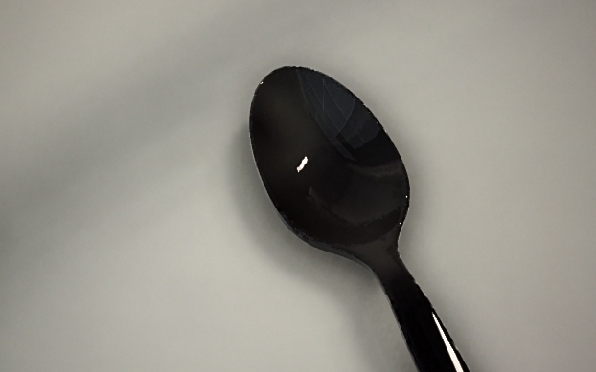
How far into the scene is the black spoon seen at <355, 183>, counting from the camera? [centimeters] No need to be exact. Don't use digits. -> Forty-three centimetres.
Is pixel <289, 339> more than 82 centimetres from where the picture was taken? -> No.
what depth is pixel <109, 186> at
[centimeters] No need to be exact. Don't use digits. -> Forty-three centimetres.
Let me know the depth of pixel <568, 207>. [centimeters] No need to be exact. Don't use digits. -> Forty-three centimetres.
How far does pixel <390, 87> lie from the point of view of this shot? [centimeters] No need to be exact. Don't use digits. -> Forty-five centimetres.
